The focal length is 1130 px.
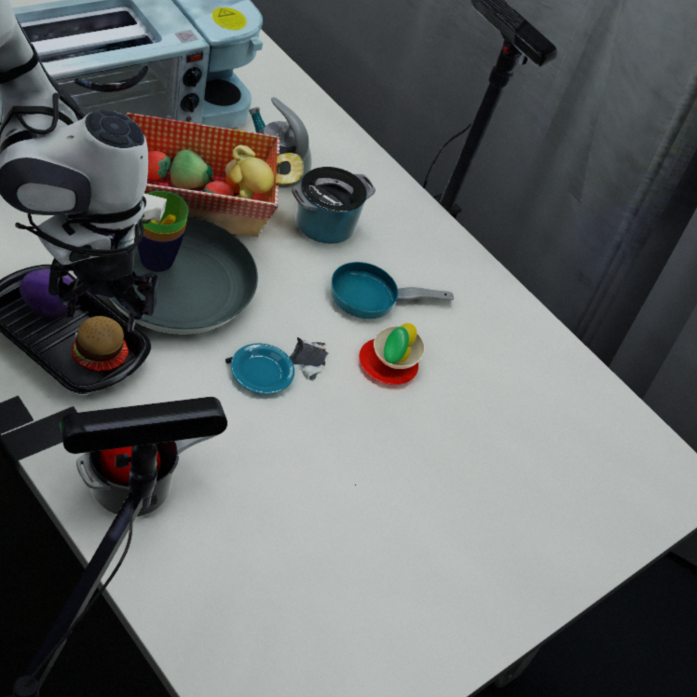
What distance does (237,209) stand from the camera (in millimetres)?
1858

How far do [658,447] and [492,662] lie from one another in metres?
0.505

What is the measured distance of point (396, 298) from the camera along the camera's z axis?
1868 millimetres

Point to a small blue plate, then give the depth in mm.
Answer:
[265, 363], 1745 mm

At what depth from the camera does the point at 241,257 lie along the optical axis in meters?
1.862

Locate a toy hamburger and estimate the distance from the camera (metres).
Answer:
[94,346], 1.631 metres

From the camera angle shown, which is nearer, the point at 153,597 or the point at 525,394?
the point at 153,597

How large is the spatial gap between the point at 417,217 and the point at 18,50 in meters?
0.866

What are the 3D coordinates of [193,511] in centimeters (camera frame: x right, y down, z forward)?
(-21.2, 22.2, 155.1)

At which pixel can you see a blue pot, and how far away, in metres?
(321, 229), 1.926 metres

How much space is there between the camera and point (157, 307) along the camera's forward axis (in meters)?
1.775

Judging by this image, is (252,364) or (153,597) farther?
(252,364)

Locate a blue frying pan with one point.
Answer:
(355,296)

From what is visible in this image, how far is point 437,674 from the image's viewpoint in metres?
1.458

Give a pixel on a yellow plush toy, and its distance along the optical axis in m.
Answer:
(243, 167), 1.889 m

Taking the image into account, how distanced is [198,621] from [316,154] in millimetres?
983

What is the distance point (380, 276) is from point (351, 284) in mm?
54

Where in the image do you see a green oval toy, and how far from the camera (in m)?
(398,341), 1.765 m

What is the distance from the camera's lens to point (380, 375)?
1.771m

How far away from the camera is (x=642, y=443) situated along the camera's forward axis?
70.63 inches

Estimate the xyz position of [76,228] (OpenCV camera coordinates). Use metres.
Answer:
(-0.345, -0.152, 1.454)

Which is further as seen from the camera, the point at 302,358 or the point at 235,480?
the point at 302,358

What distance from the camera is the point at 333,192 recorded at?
6.265 ft
